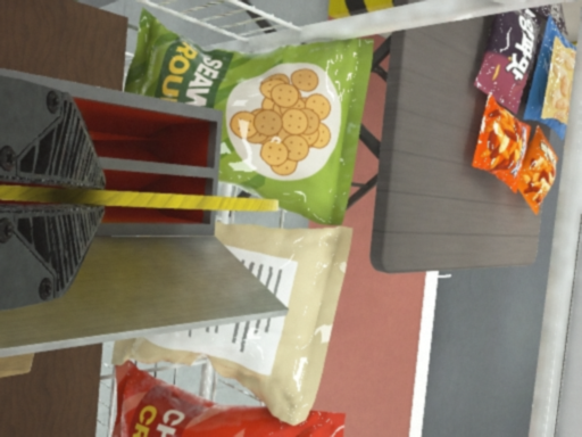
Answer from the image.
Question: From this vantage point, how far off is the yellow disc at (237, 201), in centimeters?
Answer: Estimated at 20.8 cm.

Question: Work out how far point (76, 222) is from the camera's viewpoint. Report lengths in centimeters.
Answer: Looks like 16.8 cm.

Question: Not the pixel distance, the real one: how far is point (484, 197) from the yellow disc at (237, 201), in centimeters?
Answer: Estimated: 126.1 cm.

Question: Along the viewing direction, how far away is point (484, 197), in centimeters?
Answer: About 136.5 cm.

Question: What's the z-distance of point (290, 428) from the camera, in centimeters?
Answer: 47.2 cm or so.

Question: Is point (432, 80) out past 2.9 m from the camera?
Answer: no

